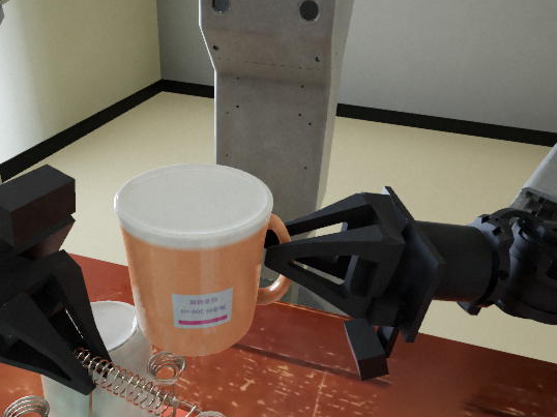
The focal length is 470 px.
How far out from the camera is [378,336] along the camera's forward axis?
39.0cm

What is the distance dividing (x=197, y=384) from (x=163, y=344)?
0.670ft

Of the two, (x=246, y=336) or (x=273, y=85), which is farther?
(x=273, y=85)

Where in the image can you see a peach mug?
(216,247)

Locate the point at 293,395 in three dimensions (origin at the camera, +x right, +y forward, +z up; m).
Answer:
(0.015, 0.487, -0.192)

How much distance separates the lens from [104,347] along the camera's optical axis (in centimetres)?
31.6

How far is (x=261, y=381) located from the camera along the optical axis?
499mm

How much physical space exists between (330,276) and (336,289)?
94.6 centimetres

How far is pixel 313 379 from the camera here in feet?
1.661

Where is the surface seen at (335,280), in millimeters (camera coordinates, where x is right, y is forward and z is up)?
(153, 1264, -193)

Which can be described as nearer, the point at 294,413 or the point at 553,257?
the point at 553,257

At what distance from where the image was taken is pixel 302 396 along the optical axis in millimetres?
486

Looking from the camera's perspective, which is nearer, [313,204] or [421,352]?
[421,352]

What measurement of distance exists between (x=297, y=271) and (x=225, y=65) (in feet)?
1.544

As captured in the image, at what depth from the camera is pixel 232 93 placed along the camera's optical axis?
0.733 meters

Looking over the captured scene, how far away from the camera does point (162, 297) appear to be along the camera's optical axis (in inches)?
11.14

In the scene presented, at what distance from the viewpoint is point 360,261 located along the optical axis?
12.39 inches

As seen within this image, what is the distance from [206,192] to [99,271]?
39.6cm
